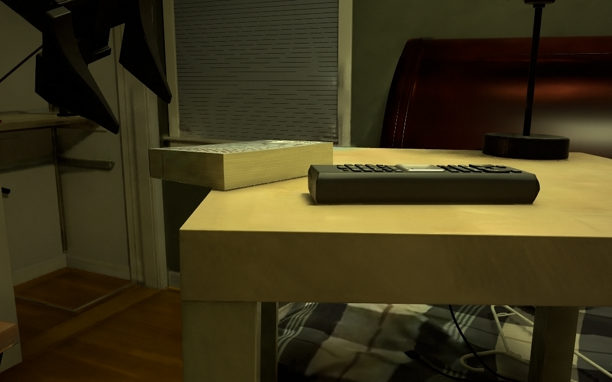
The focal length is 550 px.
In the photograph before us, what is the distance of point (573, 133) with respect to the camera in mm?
1776

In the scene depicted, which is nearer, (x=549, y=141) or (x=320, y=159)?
(x=320, y=159)

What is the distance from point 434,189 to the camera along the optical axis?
1.474 ft

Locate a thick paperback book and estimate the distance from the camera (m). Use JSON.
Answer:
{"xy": [179, 168], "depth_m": 0.521}

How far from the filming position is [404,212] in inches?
16.51

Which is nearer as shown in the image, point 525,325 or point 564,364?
point 564,364

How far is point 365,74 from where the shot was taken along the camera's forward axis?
7.944 ft

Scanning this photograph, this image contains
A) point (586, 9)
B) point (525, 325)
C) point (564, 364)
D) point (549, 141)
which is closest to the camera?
point (549, 141)

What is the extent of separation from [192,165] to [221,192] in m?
0.048

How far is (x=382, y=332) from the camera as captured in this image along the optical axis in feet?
3.726

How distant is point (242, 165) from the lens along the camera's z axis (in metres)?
0.504

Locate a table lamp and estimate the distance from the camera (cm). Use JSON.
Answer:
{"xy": [536, 149], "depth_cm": 77.3}

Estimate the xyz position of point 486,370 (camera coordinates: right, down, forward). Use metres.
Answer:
(0.345, 0.344, 1.056)

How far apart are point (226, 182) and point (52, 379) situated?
2.077 metres

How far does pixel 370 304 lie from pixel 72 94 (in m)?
0.849

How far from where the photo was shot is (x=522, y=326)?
3.995 ft

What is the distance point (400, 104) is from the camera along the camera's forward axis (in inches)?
80.37

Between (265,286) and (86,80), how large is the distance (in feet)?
0.940

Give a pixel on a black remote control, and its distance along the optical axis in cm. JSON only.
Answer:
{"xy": [347, 190], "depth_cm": 43.9}

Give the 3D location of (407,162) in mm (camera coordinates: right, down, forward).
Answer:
(134, -38, 728)
